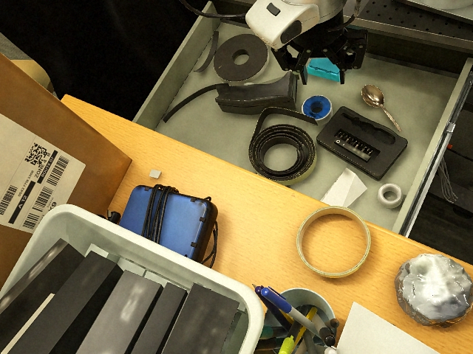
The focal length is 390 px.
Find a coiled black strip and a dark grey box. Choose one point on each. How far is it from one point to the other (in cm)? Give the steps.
Coiled black strip: pixel (289, 130), depth ≈ 69.1 cm
Dark grey box: pixel (196, 314), depth ≈ 32.5 cm
Offset across the image ≈ 23.4 cm
Depth offset = 69.1 − 32.5 = 36.6 cm
Straight-line distance = √(offset across the image² + depth offset²) = √(23.4² + 36.6²) = 43.4 cm
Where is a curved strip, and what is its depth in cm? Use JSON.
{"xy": [216, 40], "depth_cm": 83.6}
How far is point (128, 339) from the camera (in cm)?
33.5
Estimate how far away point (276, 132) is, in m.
0.701
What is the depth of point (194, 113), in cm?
79.8
